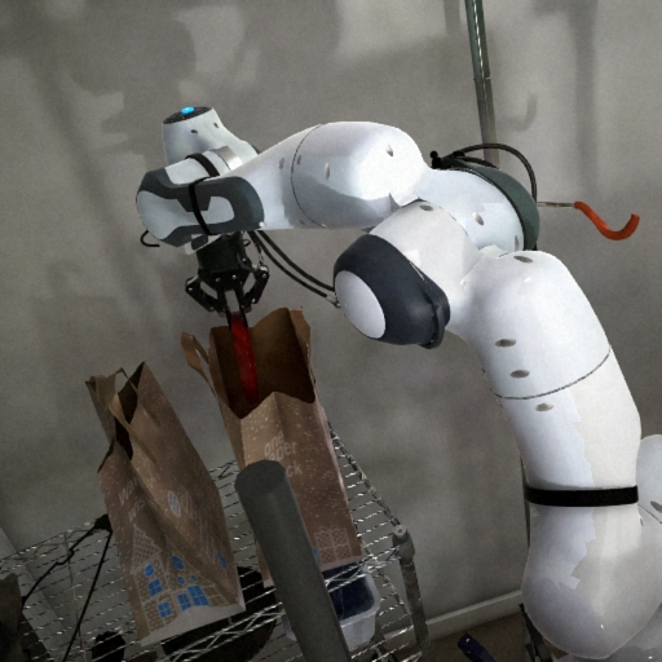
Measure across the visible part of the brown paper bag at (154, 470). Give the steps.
Physical size ≈ 43.5 cm
Edge pixels: (131, 376), (194, 628)
Size in the image = √((194 − 131)² + (628 − 376)²) = 260 px
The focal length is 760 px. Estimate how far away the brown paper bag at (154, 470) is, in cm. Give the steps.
Distance = focal length × physical size ÷ size in the image = 760 × 43.5 ÷ 260 = 127.2 cm
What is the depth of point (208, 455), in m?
1.786
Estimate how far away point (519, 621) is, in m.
2.269
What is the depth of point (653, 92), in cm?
157.2
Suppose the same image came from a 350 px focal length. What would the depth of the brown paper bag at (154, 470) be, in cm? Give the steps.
Distance = focal length × physical size ÷ size in the image = 350 × 43.5 ÷ 260 = 58.6 cm
